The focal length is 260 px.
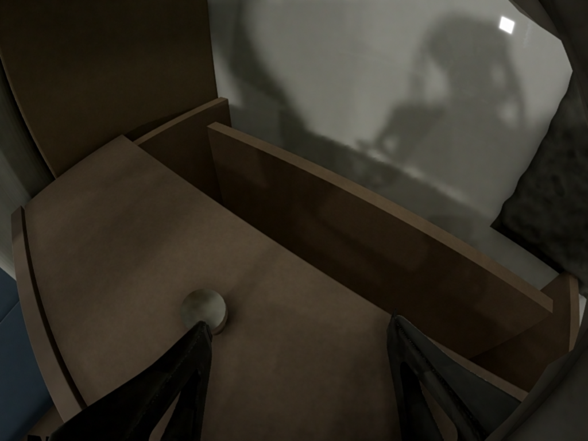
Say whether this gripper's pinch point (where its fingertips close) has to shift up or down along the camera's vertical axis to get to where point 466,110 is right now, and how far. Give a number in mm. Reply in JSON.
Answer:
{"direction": "up", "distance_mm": 140}

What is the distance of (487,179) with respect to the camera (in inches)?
7.71

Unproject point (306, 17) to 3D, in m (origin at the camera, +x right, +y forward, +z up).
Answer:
(0.013, 0.205, 0.207)

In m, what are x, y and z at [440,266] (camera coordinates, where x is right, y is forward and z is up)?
(0.153, 0.236, -0.048)

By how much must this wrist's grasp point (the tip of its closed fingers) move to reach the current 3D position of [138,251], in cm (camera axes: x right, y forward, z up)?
(-10.8, 5.4, 2.4)

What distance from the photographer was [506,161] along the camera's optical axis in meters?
0.17

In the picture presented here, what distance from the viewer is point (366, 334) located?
12.1 cm

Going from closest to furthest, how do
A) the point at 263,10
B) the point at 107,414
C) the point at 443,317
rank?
the point at 107,414, the point at 263,10, the point at 443,317

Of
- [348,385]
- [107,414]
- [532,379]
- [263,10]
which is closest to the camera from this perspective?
[107,414]

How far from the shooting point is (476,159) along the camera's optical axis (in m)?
0.19

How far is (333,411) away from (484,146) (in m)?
0.23

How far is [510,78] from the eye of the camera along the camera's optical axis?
13.0 cm

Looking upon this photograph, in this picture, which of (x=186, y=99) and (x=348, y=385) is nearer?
(x=348, y=385)

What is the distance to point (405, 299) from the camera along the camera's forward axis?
307mm

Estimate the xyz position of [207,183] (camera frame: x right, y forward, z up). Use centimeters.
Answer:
(-14.7, 41.6, 6.3)

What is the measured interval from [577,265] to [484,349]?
0.581 ft

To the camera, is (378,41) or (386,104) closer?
(378,41)

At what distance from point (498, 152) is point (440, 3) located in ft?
0.45

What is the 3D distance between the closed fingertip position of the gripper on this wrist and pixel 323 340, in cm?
3.0

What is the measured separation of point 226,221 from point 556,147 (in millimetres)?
262

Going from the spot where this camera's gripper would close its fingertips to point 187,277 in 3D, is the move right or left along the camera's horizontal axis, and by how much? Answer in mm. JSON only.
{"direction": "left", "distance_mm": 66}

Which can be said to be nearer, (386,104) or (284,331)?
(284,331)

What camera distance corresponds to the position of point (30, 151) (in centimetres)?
18.1

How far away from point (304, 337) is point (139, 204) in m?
0.16

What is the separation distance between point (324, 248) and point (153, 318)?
0.26 meters

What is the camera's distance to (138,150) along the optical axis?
0.23 m

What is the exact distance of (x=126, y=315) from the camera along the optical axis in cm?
12.1
